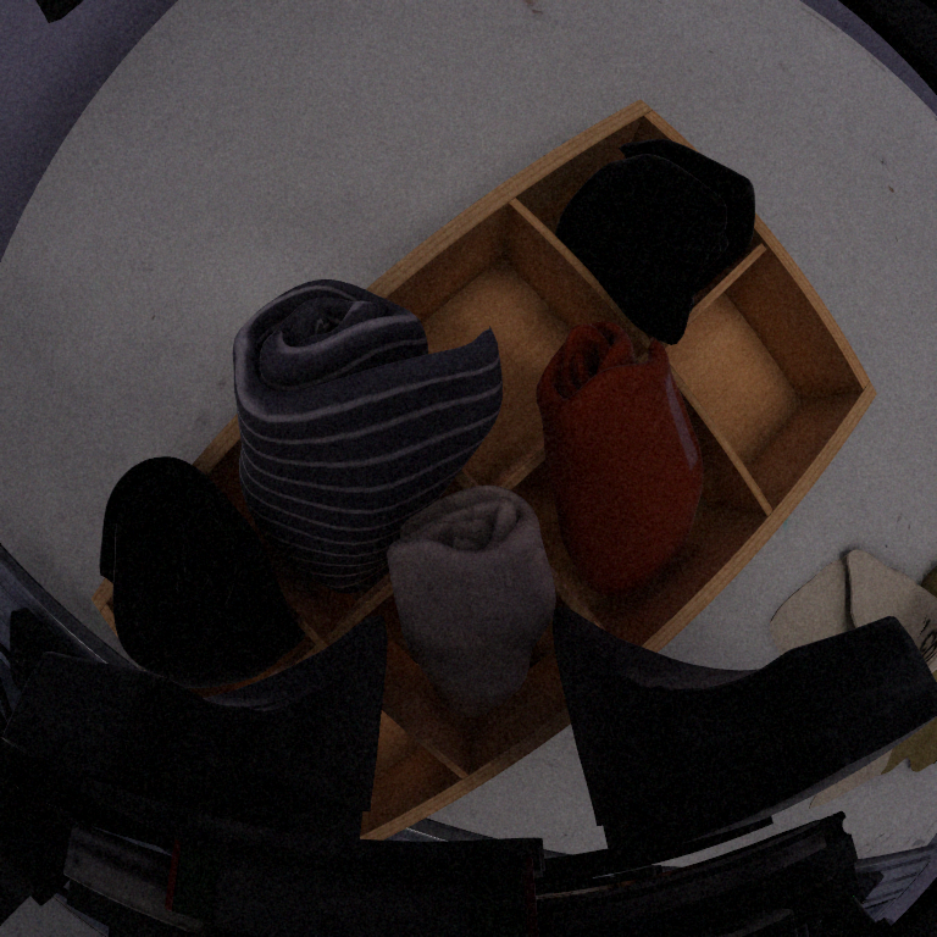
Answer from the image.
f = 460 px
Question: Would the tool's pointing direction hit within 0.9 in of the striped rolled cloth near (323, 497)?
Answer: Nope.

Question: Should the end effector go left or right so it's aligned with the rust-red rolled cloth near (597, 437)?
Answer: Right.

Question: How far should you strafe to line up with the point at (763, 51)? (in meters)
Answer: Right 0.215 m.

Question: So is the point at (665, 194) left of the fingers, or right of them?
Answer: Right.

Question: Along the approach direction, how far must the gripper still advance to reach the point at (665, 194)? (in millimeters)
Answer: 56 mm.

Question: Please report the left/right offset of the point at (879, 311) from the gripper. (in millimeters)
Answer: Right 250 mm.

